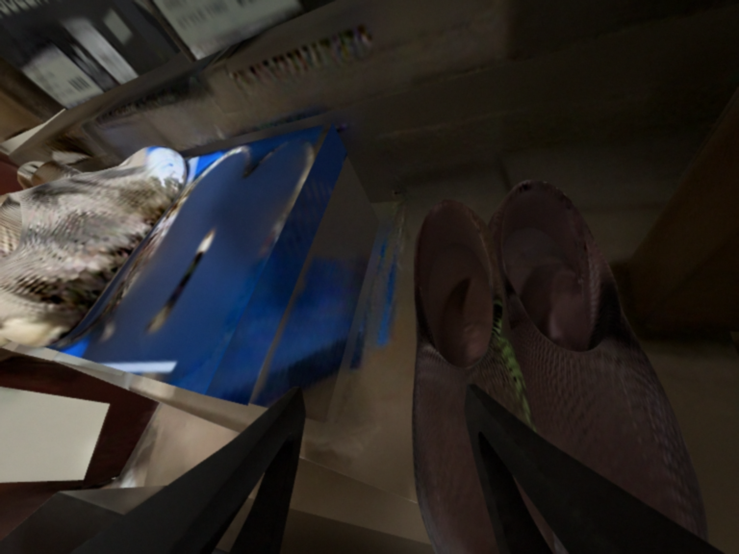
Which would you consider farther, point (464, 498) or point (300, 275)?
point (300, 275)

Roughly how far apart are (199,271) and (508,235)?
287mm

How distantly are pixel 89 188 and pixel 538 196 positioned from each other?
40.4cm

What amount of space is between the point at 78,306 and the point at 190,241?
0.10 m

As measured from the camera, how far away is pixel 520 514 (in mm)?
76

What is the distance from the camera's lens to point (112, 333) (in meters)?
0.23

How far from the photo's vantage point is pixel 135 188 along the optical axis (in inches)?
11.12

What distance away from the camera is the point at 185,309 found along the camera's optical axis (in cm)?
21.1

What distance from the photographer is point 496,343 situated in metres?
0.19

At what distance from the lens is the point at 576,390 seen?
16.7cm

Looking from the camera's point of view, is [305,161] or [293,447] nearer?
[293,447]

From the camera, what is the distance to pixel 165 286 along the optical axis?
0.775 feet

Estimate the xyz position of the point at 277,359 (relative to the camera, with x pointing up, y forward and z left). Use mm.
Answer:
(-63, 217, 70)

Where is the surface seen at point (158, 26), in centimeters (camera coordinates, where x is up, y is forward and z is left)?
(21.2, 24.0, 17.9)

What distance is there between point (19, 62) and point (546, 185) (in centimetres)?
52.5

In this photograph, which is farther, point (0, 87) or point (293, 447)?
point (0, 87)

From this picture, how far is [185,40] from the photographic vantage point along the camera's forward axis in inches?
8.52

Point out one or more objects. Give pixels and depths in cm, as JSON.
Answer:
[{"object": "blue box", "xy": [307, 356], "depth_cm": 25.0}]
